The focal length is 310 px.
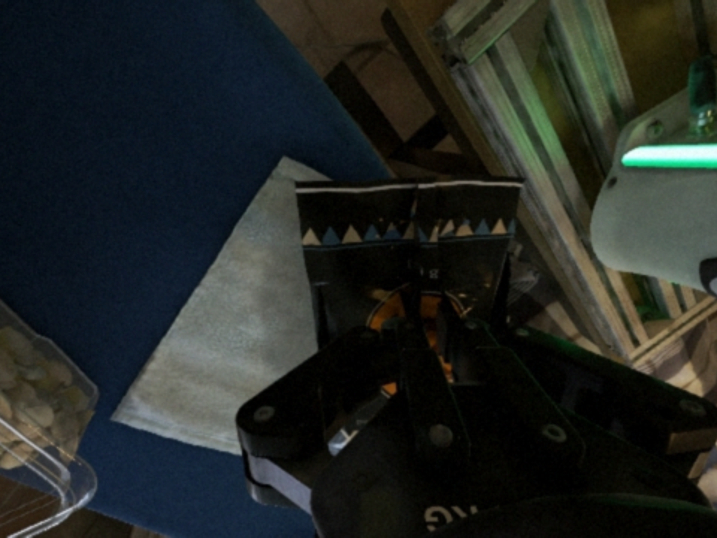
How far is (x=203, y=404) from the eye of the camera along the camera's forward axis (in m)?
0.232

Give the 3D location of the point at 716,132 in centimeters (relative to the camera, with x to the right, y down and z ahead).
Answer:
(27.4, -10.5, 22.3)

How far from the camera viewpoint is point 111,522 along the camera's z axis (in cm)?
132.0

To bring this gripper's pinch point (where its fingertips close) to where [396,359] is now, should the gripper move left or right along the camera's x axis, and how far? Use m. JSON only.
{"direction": "left", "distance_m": 0.020}

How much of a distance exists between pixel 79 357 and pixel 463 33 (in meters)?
0.350

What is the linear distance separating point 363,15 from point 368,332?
108.4 centimetres

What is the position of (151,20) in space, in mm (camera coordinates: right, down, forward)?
(-96, -116, 148)

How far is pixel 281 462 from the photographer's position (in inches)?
3.09

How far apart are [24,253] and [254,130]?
0.459ft

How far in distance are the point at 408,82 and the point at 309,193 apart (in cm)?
102.6

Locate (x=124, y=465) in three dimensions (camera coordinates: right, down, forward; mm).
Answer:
(-176, 149, 243)

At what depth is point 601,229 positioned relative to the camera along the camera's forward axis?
280 millimetres

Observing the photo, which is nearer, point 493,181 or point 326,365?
point 326,365

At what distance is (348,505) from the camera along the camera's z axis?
6.1 cm

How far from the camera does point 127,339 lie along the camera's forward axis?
20.5 cm

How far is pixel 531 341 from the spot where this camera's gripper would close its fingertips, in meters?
0.066

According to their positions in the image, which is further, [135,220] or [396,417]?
[135,220]

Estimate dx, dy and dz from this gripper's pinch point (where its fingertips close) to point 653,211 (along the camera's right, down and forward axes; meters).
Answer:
(0.203, -0.068, 0.069)

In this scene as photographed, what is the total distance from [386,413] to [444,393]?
0.017 metres

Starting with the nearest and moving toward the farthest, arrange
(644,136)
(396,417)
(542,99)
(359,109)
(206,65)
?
1. (396,417)
2. (206,65)
3. (644,136)
4. (542,99)
5. (359,109)

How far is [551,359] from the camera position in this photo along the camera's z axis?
106mm

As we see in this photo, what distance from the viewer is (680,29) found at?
0.277 m

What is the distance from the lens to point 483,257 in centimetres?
16.6

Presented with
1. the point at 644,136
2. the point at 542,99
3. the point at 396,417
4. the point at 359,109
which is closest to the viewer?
the point at 396,417

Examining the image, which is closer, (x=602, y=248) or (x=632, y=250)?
(x=632, y=250)

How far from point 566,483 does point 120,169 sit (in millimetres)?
221

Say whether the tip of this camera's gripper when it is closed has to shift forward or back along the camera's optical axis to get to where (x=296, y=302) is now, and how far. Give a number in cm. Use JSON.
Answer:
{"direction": "forward", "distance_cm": 4.6}
